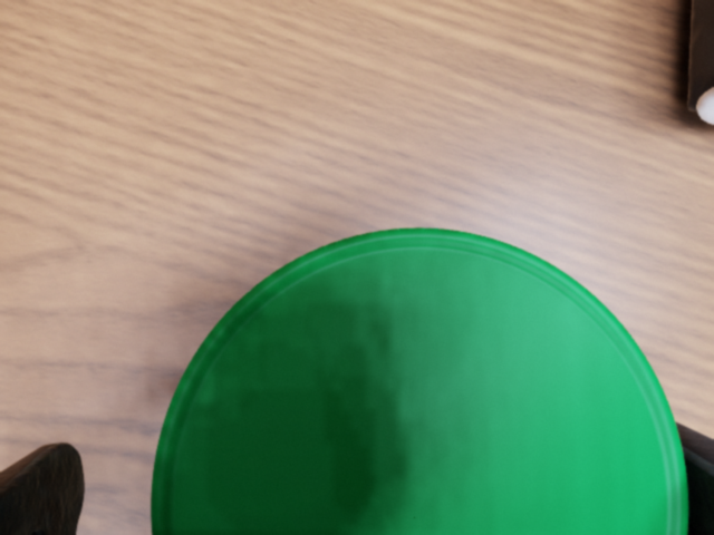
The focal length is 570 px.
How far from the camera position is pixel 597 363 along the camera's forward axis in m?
0.072

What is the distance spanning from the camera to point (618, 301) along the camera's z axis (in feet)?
0.518

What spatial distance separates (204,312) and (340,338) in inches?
3.60

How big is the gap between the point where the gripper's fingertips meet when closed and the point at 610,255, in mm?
101

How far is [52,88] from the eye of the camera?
0.159 meters

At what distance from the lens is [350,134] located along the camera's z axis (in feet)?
0.527

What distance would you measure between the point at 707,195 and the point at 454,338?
5.12 inches

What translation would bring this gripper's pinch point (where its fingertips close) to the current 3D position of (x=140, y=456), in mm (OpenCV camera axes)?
(-55, 18, 49)

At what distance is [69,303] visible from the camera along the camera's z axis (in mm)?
153

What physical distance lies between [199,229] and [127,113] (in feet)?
0.128

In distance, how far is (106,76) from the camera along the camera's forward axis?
160 millimetres

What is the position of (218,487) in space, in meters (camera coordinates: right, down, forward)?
(-0.017, 0.027, 0.068)

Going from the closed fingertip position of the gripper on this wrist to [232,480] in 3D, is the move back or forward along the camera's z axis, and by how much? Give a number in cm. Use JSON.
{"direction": "back", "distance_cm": 3.1}

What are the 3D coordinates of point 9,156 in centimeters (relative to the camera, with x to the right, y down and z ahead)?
(-9.6, -3.1, 15.6)

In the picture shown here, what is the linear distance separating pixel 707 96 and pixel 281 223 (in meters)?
0.115

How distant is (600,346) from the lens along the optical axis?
72 mm

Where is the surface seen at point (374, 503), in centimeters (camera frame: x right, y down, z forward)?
(0.2, 2.9, 6.9)

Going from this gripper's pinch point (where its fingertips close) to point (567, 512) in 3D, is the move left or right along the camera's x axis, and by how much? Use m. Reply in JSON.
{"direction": "right", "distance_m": 0.028}

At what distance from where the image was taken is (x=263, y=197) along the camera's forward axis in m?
0.158

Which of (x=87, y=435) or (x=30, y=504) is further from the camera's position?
(x=87, y=435)

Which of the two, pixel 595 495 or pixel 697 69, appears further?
pixel 697 69

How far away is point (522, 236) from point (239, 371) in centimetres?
11.0

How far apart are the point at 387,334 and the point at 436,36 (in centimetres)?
12.2

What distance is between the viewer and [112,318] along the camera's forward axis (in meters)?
0.153

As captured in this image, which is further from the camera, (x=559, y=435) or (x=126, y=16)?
(x=126, y=16)
